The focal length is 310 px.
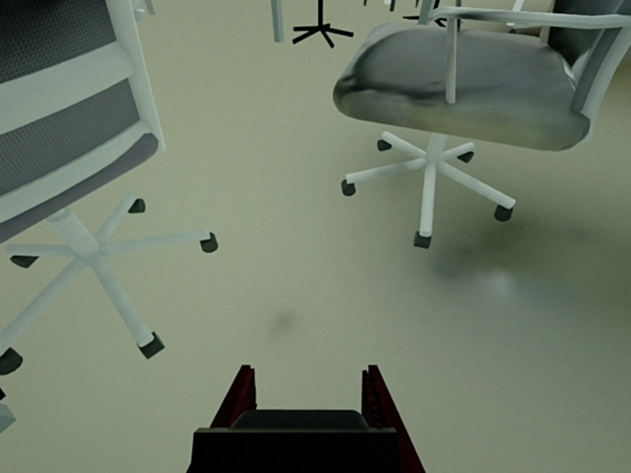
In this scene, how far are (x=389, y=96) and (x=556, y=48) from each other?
0.596 metres

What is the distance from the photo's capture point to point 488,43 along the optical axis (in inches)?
37.44

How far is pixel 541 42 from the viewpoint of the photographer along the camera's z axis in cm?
96.3

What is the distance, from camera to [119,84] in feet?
1.723

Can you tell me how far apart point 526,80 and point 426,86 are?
0.259 m

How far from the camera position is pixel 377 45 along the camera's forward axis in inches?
36.91

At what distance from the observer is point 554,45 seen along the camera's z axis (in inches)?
35.72

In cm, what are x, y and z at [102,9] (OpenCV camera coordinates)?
(-30.1, -32.1, 44.0)

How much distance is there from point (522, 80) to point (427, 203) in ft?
1.298

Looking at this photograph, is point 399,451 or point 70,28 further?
point 70,28

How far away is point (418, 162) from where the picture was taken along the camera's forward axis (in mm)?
1102

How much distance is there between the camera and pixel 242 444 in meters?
0.041

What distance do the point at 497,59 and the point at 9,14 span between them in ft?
3.369

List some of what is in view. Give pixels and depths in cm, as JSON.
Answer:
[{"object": "office chair", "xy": [538, 97], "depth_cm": 71.8}]

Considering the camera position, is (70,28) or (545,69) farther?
(545,69)

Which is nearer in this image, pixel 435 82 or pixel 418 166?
pixel 435 82

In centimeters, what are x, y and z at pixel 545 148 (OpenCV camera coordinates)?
(49.4, -18.9, 66.7)

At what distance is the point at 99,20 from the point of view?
44.4 centimetres
